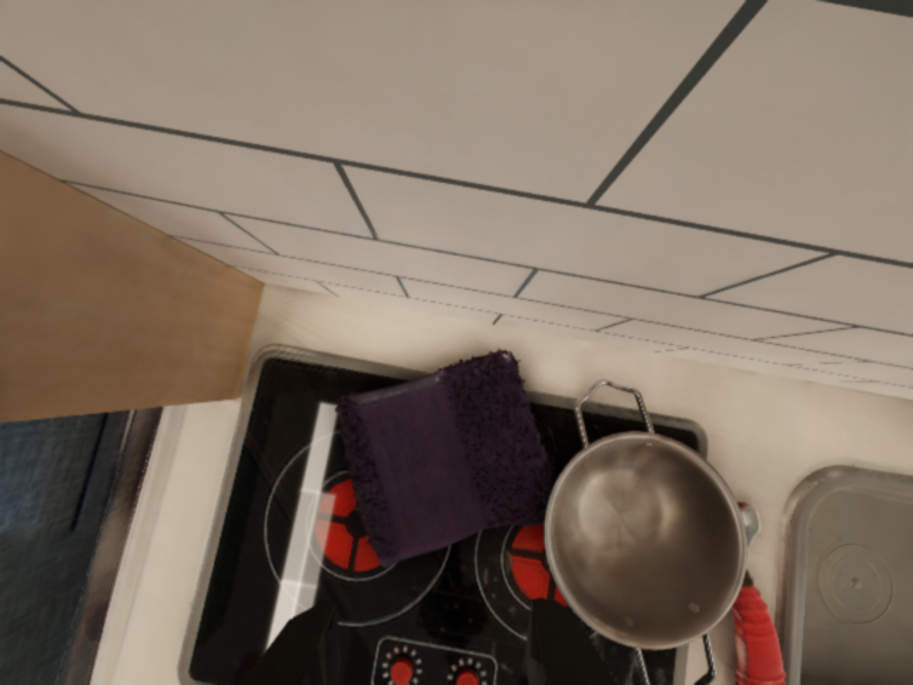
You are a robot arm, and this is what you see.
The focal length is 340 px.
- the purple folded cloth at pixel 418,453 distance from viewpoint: 18.0 cm
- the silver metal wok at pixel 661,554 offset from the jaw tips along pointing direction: 8.9 cm
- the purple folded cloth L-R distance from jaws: Left 1.4 cm
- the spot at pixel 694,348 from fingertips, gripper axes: Right 13.0 cm, up 5.7 cm, forward 9.7 cm
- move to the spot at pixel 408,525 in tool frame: Left 1.8 cm, down 3.3 cm, forward 7.8 cm
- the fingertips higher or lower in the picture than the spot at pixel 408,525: Lower
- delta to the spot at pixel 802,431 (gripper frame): Right 21.9 cm, up 0.0 cm, forward 11.8 cm
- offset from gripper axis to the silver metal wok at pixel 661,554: Right 12.2 cm, down 6.0 cm
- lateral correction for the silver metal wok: Right
